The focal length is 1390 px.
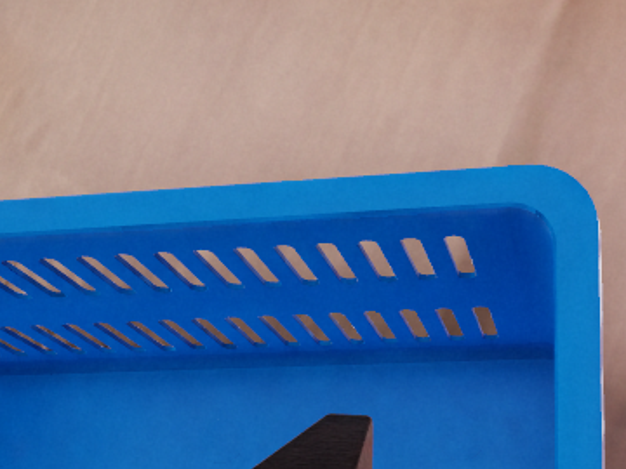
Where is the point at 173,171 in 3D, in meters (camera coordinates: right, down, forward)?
(-0.028, -0.013, 0.280)

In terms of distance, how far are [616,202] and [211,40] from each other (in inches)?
3.59

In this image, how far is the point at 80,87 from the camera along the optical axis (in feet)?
0.960

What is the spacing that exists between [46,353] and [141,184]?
0.126 feet

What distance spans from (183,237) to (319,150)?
6.7 cm

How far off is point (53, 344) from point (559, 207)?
114 mm

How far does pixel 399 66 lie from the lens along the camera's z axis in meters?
0.269

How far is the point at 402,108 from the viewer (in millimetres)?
266

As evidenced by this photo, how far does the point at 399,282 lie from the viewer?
21.7cm

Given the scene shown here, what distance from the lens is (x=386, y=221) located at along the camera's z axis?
195mm

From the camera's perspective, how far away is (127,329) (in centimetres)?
24.9

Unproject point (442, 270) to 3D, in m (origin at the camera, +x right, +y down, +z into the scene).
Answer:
(0.020, 0.005, 0.211)

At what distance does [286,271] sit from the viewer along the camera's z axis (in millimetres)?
217

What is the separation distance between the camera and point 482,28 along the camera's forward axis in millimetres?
265

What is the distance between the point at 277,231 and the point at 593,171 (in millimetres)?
74

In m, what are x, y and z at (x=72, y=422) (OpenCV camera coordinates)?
(-0.045, 0.035, 0.268)

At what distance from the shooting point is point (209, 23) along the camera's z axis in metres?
0.286
